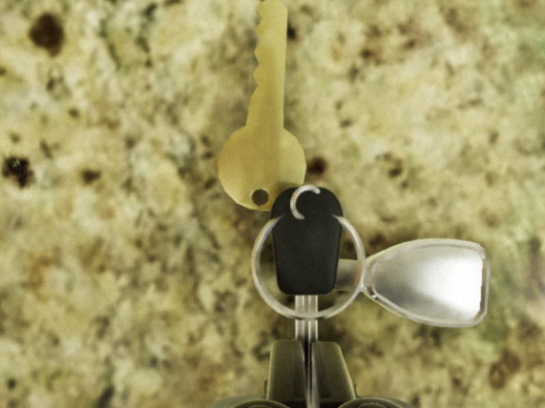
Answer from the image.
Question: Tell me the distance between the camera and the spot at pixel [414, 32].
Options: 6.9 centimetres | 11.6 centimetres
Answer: 11.6 centimetres

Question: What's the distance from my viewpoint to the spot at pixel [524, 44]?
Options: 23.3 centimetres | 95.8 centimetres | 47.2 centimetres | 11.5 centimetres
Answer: 11.5 centimetres

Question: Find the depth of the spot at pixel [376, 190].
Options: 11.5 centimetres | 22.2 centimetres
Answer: 11.5 centimetres

